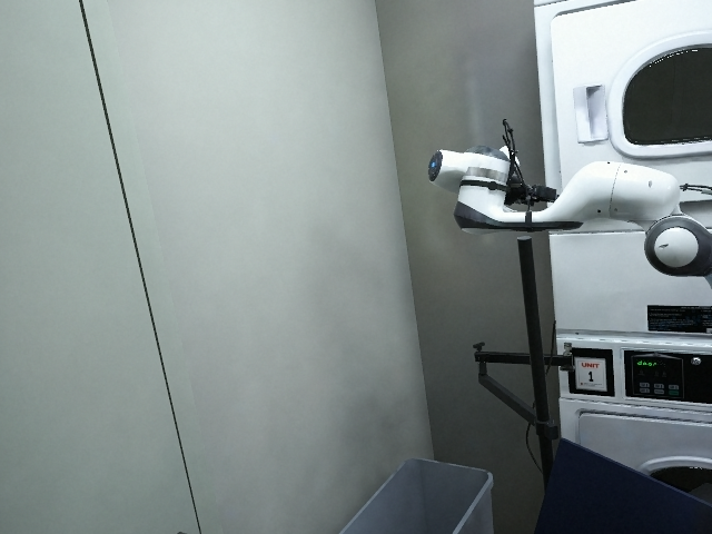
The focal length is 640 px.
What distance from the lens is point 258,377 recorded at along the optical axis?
1458 millimetres

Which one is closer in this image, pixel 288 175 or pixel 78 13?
pixel 78 13

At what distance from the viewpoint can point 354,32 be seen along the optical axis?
1857 mm

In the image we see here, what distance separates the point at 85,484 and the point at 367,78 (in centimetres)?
136.4

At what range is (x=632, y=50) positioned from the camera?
145.0 centimetres

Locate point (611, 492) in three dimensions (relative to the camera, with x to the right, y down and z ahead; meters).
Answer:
(0.417, 0.368, 1.038)

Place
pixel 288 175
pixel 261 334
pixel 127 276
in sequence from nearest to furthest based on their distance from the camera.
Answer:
pixel 127 276
pixel 261 334
pixel 288 175

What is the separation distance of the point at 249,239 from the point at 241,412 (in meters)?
0.384

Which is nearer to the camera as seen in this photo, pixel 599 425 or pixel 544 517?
pixel 544 517

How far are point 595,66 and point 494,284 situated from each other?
760mm

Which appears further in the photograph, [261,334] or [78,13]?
[261,334]

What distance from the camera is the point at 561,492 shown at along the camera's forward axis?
43.98 inches

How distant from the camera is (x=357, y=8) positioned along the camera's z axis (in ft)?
6.153

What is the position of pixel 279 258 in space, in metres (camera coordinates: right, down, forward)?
(-0.184, -0.020, 1.532)

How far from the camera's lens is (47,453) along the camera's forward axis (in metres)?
0.990

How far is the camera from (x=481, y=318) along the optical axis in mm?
2079

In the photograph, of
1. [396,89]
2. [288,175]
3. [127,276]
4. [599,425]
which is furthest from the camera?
[396,89]

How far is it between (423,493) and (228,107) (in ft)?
4.101

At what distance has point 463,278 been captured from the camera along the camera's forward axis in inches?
81.56

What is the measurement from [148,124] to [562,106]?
0.962 meters

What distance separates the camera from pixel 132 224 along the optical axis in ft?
3.732

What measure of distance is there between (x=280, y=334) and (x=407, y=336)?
70.8 cm

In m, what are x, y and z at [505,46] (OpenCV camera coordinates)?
(0.427, -0.631, 1.816)
